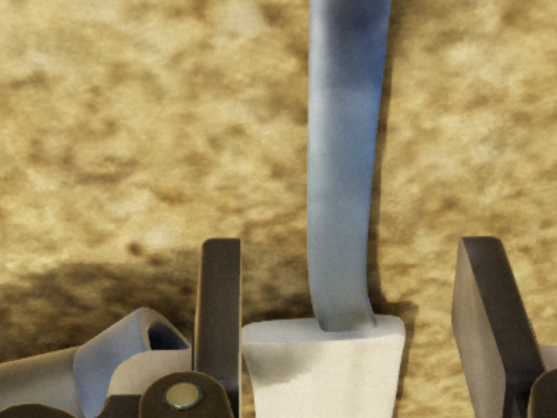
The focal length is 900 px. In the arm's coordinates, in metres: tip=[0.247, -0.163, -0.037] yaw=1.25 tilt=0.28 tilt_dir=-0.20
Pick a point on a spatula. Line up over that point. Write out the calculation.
Spatula: pixel (345, 353)
Going straight down, the gripper lands at: (326, 108)
Error right in the picture ~ 0.008 m
Error up in the picture ~ -0.091 m
Picture right, in the arm's axes = (cos(yaw), sin(yaw)) = (cos(1.25), sin(1.25)) = (0.315, 0.949)
Picture up, in the arm's axes = (-sin(yaw), cos(yaw)) = (-0.949, 0.315)
Move = error right * picture right + error up * picture up = 0.008 * (0.315, 0.949) + (-0.091) * (-0.949, 0.315) = (0.089, -0.021) m
Goal = tip + move = (0.247, -0.163) + (0.089, -0.021) = (0.336, -0.184) m
Length of the move = sqrt(0.089**2 + (-0.021)**2) = 0.091 m
Already lined up (within 0.02 m)? 0.091 >= 0.02, so no
